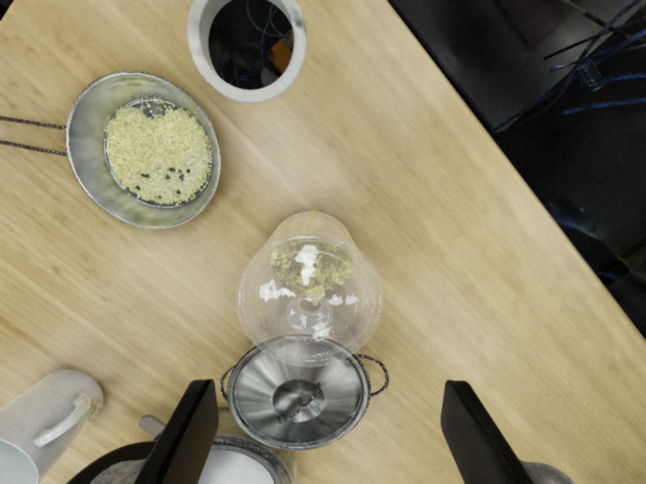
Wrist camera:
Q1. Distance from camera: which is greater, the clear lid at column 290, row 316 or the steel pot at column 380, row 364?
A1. steel pot

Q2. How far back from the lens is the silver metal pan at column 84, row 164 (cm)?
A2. 23.6

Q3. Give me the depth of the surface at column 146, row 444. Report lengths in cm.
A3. 27.7

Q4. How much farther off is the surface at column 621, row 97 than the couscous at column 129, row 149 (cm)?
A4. 69.2

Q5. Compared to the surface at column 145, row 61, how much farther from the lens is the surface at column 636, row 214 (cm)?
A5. 81.2

